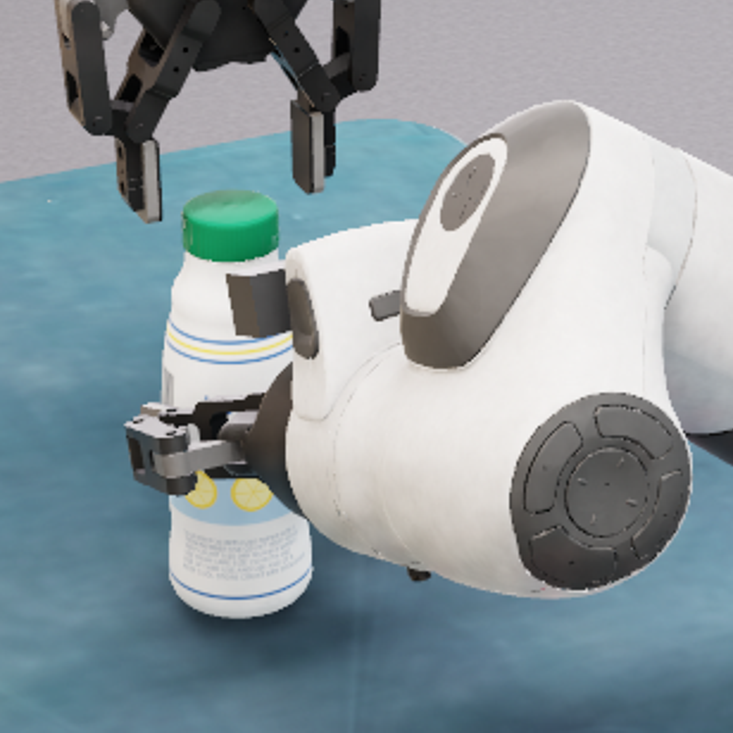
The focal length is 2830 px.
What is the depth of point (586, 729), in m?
1.196
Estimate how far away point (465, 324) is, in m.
0.999
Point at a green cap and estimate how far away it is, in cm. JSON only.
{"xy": [222, 227], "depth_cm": 119.9}
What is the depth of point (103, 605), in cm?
128.1
